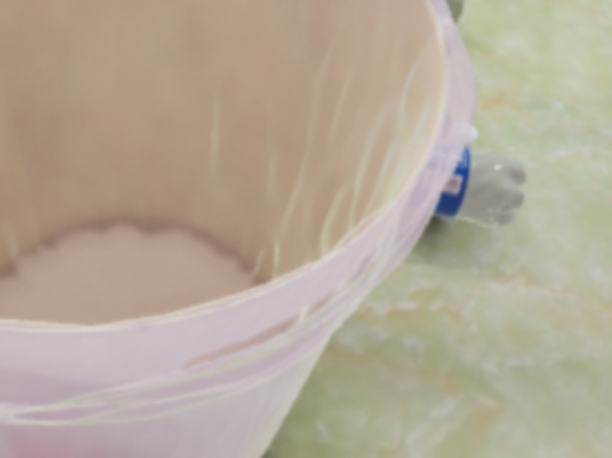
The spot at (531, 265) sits 60.4 cm from the camera.
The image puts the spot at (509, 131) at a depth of 68.6 cm.
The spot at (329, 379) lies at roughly 52.2 cm from the camera.
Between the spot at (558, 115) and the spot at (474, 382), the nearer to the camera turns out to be the spot at (474, 382).
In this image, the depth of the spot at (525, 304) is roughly 58.2 cm.
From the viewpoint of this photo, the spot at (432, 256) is 59.4 cm away.
